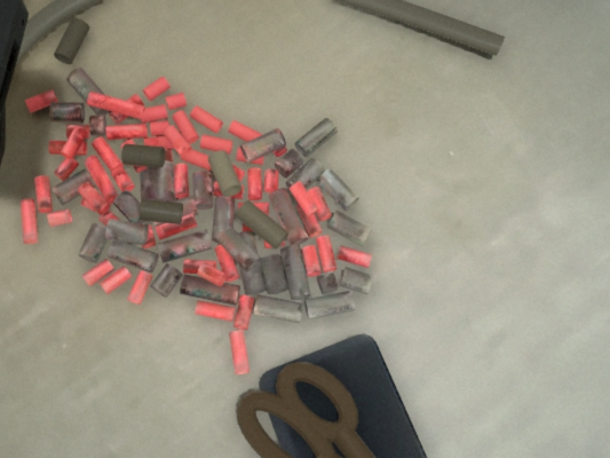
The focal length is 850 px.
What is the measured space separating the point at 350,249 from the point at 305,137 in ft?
0.232

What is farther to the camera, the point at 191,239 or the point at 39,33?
the point at 39,33

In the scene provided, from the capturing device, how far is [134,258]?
0.466 metres

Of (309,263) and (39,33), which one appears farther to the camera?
(39,33)

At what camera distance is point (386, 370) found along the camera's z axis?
0.459m

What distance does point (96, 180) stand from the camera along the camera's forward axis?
48.3 cm

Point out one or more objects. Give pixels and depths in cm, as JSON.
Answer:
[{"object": "mottled grey tube segment", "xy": [144, 263], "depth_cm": 46.6}, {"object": "long grey tube", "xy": [493, 46], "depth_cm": 51.4}]

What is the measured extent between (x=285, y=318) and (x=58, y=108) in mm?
180

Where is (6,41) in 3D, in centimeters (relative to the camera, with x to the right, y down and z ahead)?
(-10.6, -6.7, 30.1)

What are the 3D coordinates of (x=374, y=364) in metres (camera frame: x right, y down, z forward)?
(0.038, 0.073, 0.459)

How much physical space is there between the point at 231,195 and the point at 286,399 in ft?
0.388

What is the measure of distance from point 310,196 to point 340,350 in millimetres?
91

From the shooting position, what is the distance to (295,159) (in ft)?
1.607

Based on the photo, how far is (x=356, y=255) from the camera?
47.7 cm

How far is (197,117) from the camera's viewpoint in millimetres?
498

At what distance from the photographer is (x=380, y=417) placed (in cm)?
45.1

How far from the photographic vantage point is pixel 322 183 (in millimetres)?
489
